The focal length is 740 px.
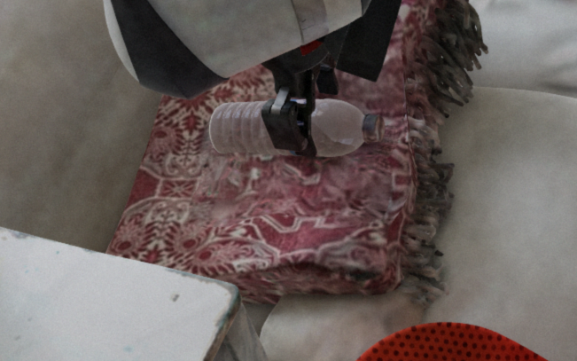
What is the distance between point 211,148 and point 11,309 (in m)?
0.34

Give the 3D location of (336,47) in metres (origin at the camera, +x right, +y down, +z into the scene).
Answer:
(0.038, -0.106, 0.588)

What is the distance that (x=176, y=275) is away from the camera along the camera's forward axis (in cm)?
56.6

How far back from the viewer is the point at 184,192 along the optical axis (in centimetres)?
84.6

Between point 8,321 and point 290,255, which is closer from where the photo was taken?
point 8,321

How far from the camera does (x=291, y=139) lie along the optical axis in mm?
684

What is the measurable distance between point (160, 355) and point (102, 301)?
0.242ft

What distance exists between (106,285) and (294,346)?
0.22 meters

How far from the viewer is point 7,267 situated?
0.61 meters

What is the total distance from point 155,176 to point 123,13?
0.43 meters

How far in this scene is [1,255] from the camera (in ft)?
2.04

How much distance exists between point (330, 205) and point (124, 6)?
0.37m

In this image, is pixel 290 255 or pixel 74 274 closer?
pixel 74 274

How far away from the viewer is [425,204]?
76.0 centimetres

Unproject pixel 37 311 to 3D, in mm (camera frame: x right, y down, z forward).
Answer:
(-189, 99, 574)

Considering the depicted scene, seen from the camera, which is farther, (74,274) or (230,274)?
(230,274)

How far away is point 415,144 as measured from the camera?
80.5 centimetres

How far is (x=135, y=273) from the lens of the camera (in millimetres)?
576

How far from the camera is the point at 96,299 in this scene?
56.8 cm

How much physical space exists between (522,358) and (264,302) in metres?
0.31

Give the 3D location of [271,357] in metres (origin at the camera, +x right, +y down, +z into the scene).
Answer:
(-0.016, 0.173, 0.727)
